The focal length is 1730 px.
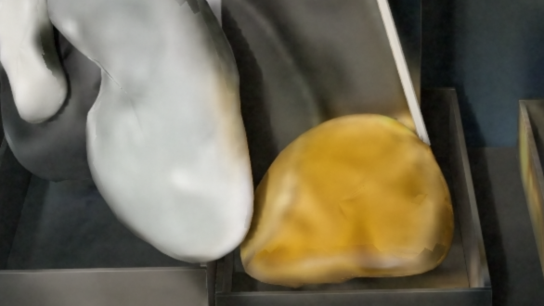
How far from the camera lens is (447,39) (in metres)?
1.268

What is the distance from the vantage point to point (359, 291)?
99.7 cm

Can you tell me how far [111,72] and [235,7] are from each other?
3.93 inches

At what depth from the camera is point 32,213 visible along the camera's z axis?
119.7 centimetres

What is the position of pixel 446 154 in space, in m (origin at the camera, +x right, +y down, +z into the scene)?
(0.127, 0.001, 1.252)

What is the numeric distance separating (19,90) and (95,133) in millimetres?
63

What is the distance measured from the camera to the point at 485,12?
1.257 metres

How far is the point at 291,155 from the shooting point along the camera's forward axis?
3.386 feet

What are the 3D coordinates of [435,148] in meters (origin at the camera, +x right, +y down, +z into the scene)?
(0.119, -0.003, 1.250)

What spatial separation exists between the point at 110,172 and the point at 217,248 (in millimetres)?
75

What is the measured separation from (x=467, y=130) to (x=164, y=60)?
0.405m

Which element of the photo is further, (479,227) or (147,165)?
(479,227)

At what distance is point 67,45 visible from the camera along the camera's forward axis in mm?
1030

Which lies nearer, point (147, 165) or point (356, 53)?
point (147, 165)

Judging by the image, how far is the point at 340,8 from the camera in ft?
3.377

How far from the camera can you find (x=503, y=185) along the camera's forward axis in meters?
1.219
